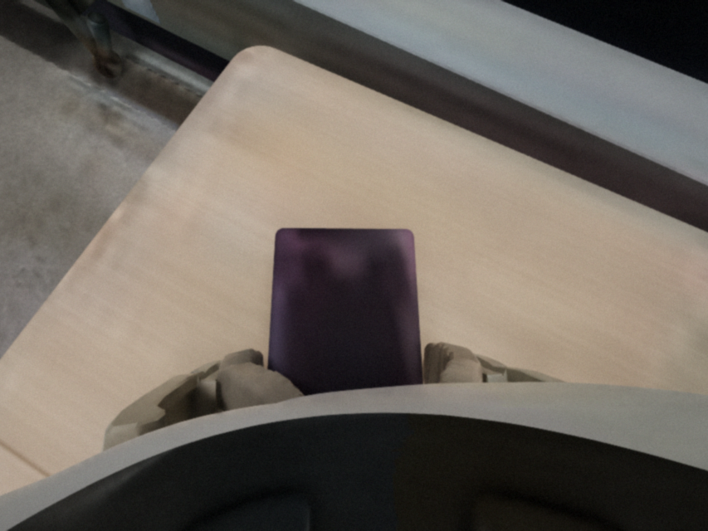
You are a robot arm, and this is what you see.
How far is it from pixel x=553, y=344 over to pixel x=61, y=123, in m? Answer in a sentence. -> It comes to 1.007 meters.
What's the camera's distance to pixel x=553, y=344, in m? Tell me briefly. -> Roughly 0.199 meters from the viewpoint.
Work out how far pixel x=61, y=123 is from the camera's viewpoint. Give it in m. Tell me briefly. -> Depth: 0.712 meters.
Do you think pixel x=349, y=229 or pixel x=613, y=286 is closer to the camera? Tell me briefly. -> Pixel x=349, y=229, it seems.
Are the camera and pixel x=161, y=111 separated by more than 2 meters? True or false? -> False.
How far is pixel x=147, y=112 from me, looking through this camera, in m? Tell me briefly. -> About 0.736 meters.
